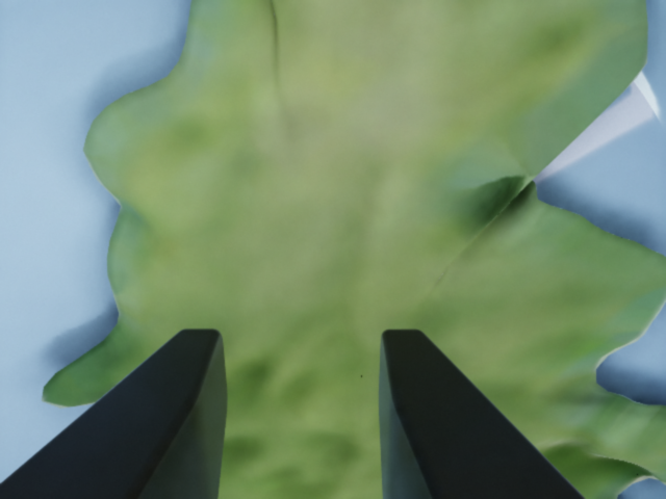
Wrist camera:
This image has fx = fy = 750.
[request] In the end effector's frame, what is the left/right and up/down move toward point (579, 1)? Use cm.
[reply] 3.5cm right; 3.2cm up
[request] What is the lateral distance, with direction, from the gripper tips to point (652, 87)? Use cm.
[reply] 5.1cm right
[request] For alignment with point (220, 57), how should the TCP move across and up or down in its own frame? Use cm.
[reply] 1.2cm left; 2.5cm up
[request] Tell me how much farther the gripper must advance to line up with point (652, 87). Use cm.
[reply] 4.4cm
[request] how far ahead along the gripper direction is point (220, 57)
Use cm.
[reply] 3.5cm
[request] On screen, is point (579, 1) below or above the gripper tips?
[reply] above
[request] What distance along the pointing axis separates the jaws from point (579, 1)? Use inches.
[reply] 1.4in
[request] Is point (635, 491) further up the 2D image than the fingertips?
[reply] no
